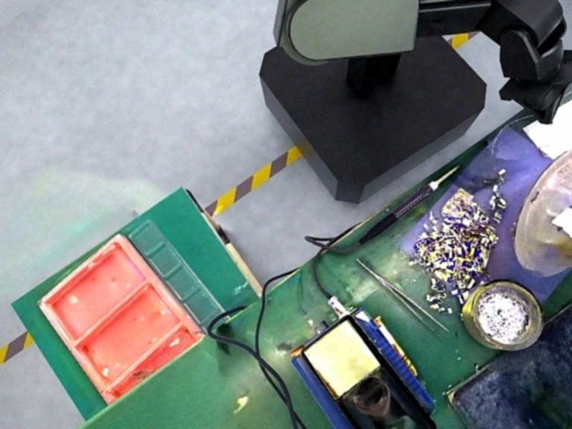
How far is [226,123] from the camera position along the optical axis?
1718mm

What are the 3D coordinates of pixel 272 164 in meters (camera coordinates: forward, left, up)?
(1.654, 0.051, 0.198)

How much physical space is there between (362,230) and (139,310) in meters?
0.616

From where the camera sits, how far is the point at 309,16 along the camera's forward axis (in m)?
0.516

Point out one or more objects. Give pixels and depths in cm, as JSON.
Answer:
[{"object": "black soldering iron", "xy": [398, 214], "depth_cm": 69.0}, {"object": "clear tray", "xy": [179, 275], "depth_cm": 104.1}, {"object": "iron holder", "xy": [369, 399], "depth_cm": 48.4}, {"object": "black cord", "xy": [357, 243], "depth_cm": 68.8}, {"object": "blue mat", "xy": [498, 265], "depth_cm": 67.4}, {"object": "yellow sponge", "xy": [347, 365], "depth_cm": 54.1}]

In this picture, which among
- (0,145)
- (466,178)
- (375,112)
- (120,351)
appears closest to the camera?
(466,178)

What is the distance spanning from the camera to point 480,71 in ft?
5.579

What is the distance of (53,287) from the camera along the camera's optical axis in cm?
106.0

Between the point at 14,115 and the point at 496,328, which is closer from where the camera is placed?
the point at 496,328

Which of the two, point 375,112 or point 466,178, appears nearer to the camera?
point 466,178

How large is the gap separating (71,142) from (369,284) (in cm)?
153.2

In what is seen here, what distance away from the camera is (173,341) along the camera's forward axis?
39.36 inches

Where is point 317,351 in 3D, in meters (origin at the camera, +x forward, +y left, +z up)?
(0.548, -0.041, -0.179)

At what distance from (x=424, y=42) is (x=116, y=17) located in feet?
4.433

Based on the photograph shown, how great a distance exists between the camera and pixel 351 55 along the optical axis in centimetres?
55.1

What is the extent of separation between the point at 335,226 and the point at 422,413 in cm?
106.3

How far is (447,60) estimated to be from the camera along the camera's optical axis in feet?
4.736

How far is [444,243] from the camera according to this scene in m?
0.674
